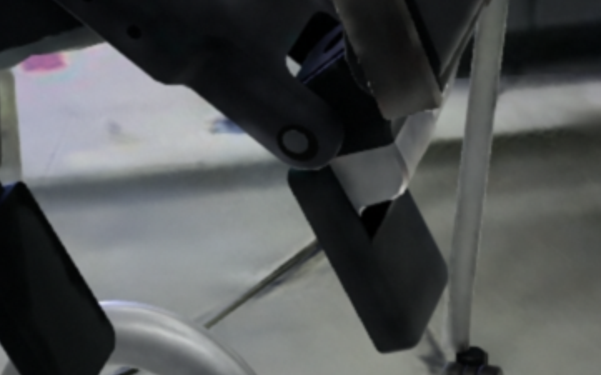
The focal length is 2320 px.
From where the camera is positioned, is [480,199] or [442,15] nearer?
[442,15]

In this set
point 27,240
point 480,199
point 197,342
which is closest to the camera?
point 27,240

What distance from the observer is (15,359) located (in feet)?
1.341

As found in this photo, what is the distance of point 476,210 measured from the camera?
187.0 centimetres

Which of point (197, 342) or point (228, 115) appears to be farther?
point (197, 342)

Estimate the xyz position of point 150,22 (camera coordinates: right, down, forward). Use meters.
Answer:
(-0.022, -0.025, 0.346)

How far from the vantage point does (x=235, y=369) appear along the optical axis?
0.674m

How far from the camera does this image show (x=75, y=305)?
41.9 cm

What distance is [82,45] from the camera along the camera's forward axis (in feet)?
1.194

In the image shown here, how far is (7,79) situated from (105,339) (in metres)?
1.876

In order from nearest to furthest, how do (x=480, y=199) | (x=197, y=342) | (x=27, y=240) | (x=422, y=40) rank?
(x=422, y=40) < (x=27, y=240) < (x=197, y=342) < (x=480, y=199)

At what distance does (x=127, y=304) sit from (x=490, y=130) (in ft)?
3.914

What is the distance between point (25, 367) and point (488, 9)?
144.2 centimetres

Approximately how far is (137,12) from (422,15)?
43 millimetres

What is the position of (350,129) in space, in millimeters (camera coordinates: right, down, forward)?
(8, -9, 357)

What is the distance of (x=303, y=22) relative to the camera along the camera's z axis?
0.363 meters

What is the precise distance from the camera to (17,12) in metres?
0.363

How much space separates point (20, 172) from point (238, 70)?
6.540ft

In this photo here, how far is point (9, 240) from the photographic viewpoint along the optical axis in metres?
0.407

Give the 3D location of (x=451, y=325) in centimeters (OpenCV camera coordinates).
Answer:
(12.4, 11.3, 189.4)

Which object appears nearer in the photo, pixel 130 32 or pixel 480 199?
pixel 130 32

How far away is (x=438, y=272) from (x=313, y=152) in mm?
43

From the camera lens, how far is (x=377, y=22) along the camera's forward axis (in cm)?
33.5
